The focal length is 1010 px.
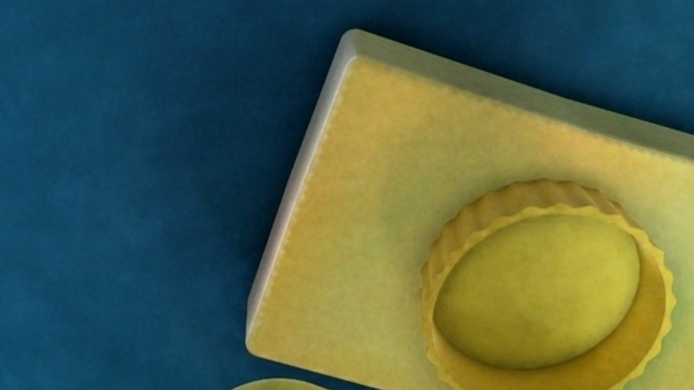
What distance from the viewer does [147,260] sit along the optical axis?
0.23m

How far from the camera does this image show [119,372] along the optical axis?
239 mm

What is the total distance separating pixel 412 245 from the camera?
198 millimetres

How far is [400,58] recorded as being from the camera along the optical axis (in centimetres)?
18.9

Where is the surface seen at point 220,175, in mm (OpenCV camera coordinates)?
(-27, -4, 218)

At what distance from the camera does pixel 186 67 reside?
0.21 meters

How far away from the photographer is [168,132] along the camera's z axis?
213mm

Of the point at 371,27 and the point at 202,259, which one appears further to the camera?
the point at 202,259

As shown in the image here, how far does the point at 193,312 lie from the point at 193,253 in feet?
0.05

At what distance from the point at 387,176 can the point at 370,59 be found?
0.02 m

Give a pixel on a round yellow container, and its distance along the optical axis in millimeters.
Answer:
(525,275), 201 millimeters

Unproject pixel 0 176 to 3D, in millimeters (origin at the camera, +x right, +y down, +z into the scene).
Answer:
(-75, -4, 215)

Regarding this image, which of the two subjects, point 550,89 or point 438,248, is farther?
point 550,89

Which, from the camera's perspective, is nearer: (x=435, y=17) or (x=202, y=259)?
(x=435, y=17)

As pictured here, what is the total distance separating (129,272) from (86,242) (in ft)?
0.04

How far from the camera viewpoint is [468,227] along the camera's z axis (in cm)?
18.5

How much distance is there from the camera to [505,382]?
206mm
